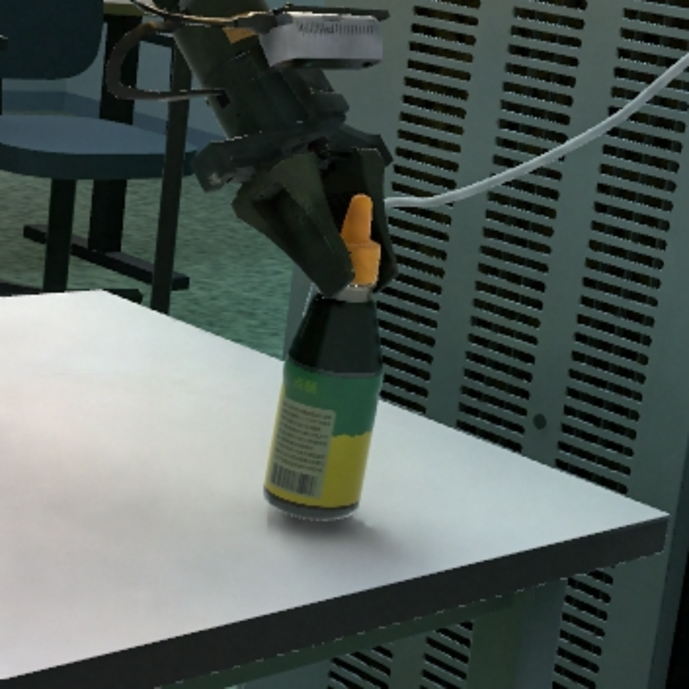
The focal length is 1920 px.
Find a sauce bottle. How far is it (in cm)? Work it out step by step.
Location: (307, 461)
Edge pixels: (279, 390), (376, 407)
Size in the image = √((376 - 279)² + (407 - 390)²) = 98 px
True size ≈ 5.4 cm
Distance from the camera = focal length × true size / size in the image = 1920 × 5.4 / 98 = 105.8 cm
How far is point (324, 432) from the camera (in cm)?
104.7
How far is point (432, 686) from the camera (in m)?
1.560
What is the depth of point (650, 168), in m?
1.373
